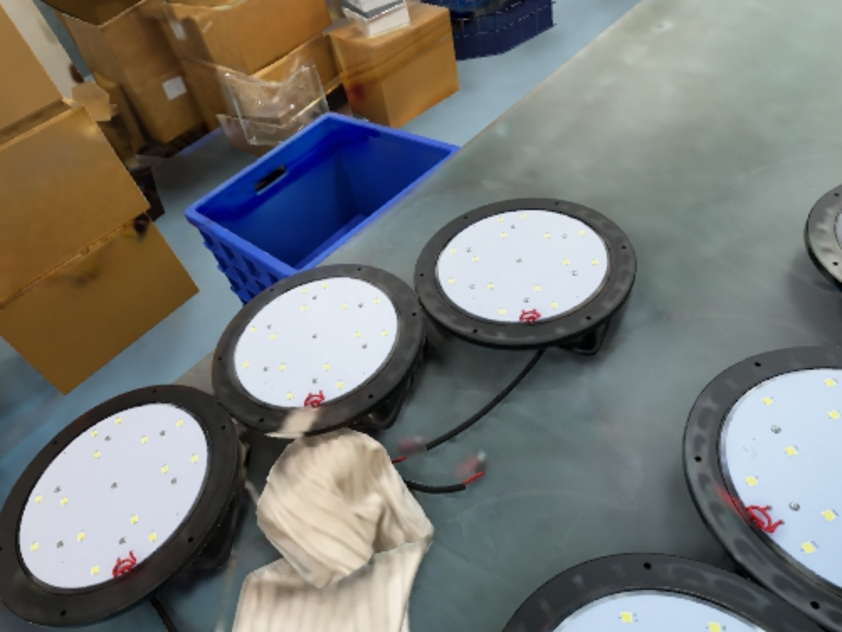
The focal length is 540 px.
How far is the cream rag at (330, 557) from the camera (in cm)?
39.2
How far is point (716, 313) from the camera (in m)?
0.481
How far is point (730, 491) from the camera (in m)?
0.334
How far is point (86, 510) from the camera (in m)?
0.425
